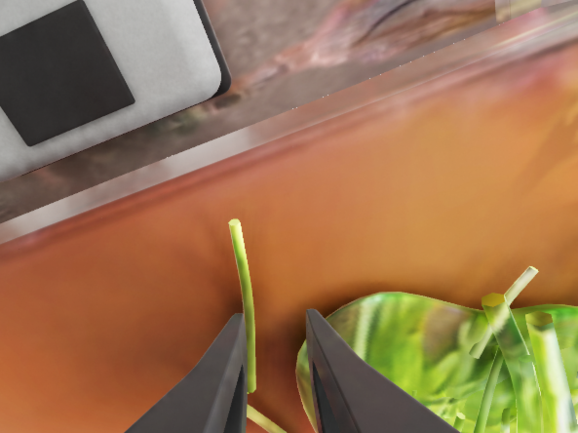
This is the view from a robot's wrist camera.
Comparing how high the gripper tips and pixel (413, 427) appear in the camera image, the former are higher.
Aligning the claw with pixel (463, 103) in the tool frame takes 2.0 inches to the right and 2.6 inches up.
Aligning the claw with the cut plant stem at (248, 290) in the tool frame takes 0.3 inches to the left and 0.4 inches up.
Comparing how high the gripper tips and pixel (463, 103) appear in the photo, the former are lower.
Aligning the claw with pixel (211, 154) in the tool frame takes 0.8 inches to the left and 1.8 inches up.
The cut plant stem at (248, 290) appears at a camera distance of 4.4 inches.
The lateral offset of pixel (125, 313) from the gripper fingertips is 2.0 inches to the left.
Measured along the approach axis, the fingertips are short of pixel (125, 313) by 0.4 inches.
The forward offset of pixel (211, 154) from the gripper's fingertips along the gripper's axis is 1.2 inches.
